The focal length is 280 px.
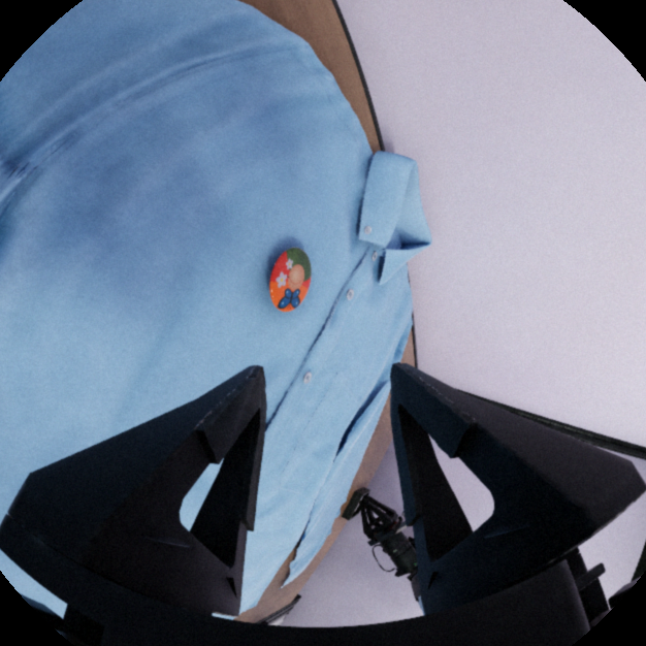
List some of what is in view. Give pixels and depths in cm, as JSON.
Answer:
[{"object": "orange brooch", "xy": [292, 267], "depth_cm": 17.5}]

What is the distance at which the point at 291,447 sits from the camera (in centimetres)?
25.1

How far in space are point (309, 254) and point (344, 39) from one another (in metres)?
0.21

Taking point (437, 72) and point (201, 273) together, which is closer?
point (201, 273)

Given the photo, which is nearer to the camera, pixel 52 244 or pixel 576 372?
pixel 52 244

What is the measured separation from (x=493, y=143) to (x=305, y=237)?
0.761 feet

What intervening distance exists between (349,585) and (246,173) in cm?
87.0

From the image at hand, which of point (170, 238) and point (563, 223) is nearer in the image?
point (170, 238)

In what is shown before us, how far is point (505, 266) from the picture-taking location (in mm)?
334

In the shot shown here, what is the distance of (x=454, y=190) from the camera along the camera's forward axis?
0.29 m

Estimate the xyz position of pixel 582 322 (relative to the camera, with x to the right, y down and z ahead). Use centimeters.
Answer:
(40.8, -0.2, 30.5)

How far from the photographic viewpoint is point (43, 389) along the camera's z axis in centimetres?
7.2

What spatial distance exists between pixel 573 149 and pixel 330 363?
13.49 inches

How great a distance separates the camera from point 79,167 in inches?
2.64

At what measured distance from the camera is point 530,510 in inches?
0.99

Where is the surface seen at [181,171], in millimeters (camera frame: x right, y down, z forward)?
(-65, -70, 104)

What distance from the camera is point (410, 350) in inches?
21.70

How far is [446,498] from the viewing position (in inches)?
2.47
